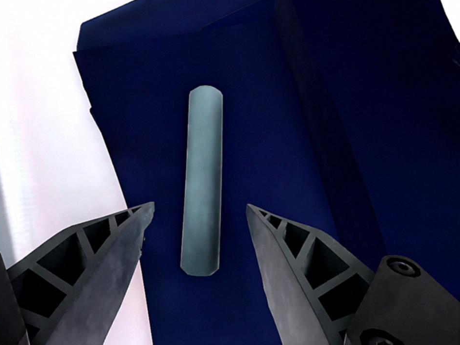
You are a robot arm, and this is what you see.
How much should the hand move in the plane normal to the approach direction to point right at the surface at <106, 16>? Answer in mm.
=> To center the surface at <106, 16> on the tool axis, the gripper moves 59 millimeters to the left and 88 millimeters up.
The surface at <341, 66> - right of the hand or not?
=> yes
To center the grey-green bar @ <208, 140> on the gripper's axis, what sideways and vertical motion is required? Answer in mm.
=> It's 4 millimeters to the right and 24 millimeters up in the gripper's frame.
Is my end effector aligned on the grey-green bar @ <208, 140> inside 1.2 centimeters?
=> no
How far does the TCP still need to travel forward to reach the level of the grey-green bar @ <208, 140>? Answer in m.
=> 0.022 meters or so.
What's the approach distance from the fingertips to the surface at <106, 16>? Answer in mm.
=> That'd be 78 millimeters.
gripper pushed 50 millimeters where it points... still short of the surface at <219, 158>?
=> no
